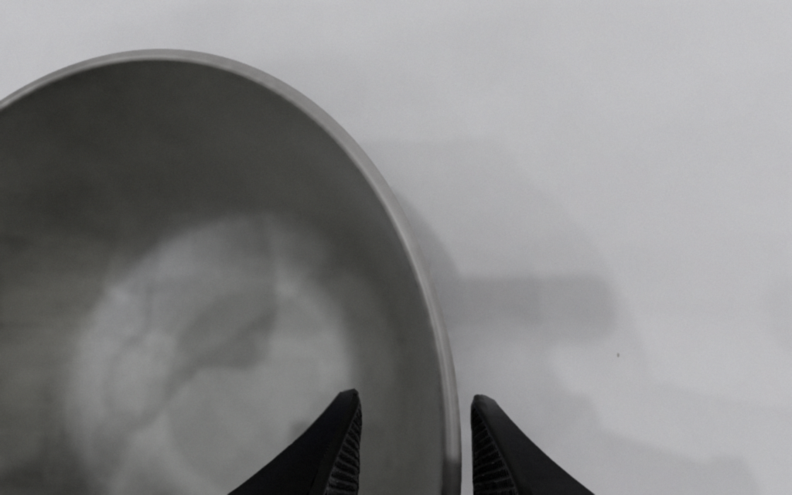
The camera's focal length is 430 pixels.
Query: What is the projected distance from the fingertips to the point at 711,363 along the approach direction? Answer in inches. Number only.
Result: 1.8
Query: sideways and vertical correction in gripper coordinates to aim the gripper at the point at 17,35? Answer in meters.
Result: left by 0.277 / up by 0.142
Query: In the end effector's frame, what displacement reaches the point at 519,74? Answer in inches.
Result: right by 1.9 / up by 3.9 / forward by 4.5
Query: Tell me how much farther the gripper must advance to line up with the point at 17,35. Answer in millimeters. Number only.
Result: 222
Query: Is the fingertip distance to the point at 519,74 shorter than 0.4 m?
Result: Yes
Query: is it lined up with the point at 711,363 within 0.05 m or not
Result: No
